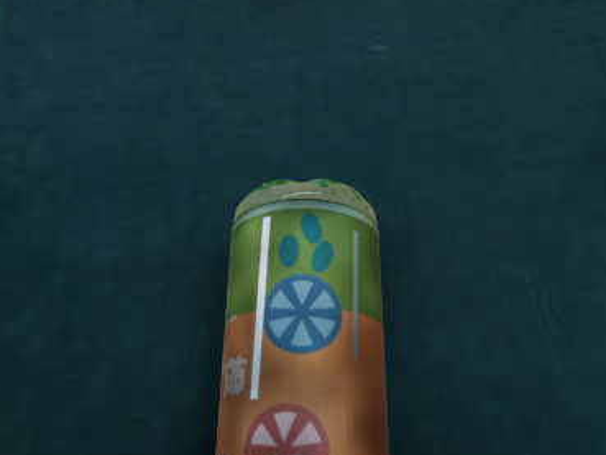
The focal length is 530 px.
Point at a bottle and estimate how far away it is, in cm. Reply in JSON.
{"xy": [294, 253], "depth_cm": 18.7}
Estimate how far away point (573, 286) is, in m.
0.248
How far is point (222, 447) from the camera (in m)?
0.175
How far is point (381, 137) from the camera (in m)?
0.285
